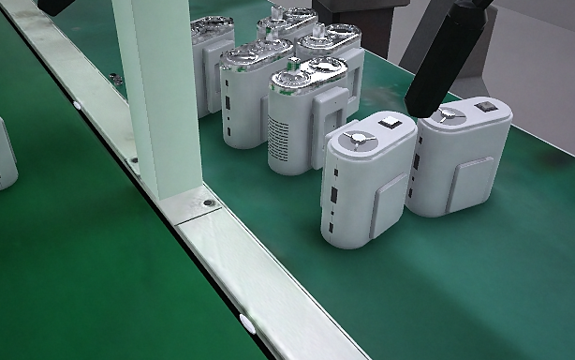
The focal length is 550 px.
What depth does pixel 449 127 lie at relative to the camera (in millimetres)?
367

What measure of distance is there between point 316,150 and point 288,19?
0.522ft

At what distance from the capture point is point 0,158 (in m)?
0.417

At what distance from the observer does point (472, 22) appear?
0.150 metres

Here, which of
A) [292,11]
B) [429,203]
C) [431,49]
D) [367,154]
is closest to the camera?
[431,49]

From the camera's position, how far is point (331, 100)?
418 millimetres

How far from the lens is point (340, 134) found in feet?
1.170

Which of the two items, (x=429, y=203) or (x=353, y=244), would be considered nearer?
(x=353, y=244)

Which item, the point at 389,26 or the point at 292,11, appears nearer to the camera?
the point at 292,11

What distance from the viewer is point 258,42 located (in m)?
0.471

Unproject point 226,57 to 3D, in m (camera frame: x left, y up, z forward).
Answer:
(0.050, 0.100, 0.449)

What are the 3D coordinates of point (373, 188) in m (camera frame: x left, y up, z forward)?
(-0.056, -0.006, 0.354)

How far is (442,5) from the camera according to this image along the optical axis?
3.582 feet

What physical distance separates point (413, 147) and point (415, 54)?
32.63 inches

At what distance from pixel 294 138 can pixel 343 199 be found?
0.091 m

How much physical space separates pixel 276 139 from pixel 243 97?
0.048m

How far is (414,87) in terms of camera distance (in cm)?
17.1
